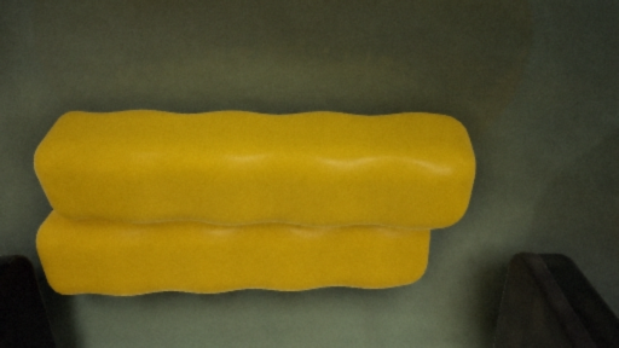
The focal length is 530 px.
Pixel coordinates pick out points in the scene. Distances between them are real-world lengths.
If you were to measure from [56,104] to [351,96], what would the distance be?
3.7cm

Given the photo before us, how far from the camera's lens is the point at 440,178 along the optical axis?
0.06 m

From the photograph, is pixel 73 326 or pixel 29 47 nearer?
pixel 29 47

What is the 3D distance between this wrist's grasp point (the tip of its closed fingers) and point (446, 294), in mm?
27

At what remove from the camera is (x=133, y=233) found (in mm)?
65

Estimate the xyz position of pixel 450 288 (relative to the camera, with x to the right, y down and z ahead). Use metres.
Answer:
(0.021, 0.017, 0.081)

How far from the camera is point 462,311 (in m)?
0.08

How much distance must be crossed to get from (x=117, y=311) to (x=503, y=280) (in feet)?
0.19

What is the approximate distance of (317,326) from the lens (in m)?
0.09

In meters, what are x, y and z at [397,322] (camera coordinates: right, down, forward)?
(0.014, 0.024, 0.085)

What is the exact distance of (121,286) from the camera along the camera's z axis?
2.68 inches

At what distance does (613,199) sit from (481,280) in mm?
23

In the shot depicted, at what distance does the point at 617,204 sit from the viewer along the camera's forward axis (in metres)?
0.06

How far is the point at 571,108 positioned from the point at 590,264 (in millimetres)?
23

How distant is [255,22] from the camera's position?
0.06 m

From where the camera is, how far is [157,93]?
68mm

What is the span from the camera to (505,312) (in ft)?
0.23

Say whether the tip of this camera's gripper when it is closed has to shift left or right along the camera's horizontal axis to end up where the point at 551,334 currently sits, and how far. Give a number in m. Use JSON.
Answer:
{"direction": "right", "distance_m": 0.030}

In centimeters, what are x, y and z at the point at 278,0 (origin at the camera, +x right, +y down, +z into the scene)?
(-0.3, -1.9, 5.7)

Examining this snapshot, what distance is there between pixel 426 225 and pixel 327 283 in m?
0.02

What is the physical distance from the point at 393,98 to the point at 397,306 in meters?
0.04

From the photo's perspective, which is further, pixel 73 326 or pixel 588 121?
pixel 73 326

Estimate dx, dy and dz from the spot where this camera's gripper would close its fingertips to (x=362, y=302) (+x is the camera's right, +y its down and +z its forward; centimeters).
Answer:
(1.3, 0.5, 1.0)
